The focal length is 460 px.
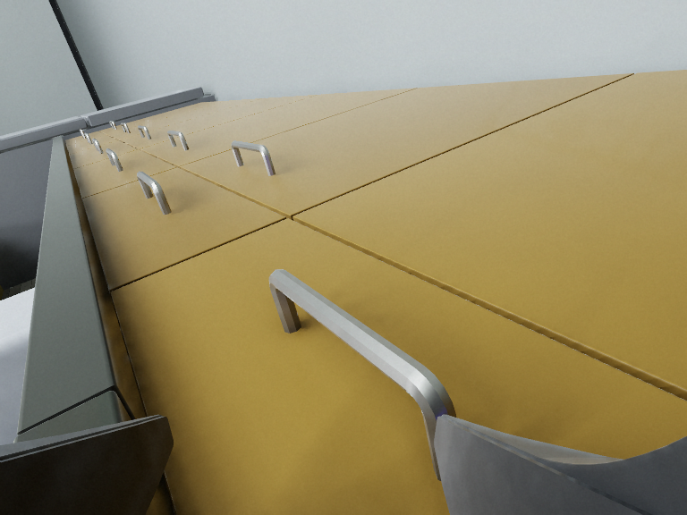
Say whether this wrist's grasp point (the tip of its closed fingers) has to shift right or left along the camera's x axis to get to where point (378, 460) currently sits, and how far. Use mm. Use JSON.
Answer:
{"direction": "right", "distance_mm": 24}

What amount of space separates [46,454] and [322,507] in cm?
9.4

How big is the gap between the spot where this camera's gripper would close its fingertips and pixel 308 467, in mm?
42

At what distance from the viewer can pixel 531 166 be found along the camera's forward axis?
1.270ft

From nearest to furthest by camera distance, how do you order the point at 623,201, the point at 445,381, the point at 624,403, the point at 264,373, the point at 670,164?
the point at 624,403
the point at 445,381
the point at 264,373
the point at 623,201
the point at 670,164

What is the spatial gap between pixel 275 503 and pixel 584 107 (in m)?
0.539

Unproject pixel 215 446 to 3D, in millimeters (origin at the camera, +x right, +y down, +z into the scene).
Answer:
(-51, 75, 181)

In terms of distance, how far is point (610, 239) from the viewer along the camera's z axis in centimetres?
25.4

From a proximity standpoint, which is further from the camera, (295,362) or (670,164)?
(670,164)

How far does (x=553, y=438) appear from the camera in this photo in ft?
0.492

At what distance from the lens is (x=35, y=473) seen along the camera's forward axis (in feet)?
0.245

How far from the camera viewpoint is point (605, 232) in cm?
26.1

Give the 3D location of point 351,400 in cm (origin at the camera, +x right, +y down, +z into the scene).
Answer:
(0.3, 5.8, 18.7)

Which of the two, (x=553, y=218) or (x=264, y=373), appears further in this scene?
(x=553, y=218)

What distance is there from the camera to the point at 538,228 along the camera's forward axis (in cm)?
28.4

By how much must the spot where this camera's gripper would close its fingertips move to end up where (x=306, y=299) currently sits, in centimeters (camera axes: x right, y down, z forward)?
(-0.4, -3.0, 6.5)

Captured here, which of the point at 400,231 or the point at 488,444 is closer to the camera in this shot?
the point at 488,444

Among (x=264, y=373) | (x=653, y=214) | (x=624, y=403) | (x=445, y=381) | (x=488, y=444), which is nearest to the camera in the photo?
(x=488, y=444)

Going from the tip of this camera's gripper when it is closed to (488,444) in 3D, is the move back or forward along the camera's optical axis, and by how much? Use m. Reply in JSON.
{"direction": "back", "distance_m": 0.044}

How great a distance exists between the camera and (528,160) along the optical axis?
1.324 ft

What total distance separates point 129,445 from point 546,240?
240 mm

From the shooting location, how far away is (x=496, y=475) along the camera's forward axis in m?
0.082

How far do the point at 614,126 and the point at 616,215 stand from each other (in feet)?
0.682

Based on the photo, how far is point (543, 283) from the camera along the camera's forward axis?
230mm

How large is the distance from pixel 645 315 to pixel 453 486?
5.28 inches

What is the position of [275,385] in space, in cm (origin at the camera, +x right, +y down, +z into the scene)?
(-3.0, 5.8, 20.6)

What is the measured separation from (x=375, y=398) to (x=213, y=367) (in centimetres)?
9.0
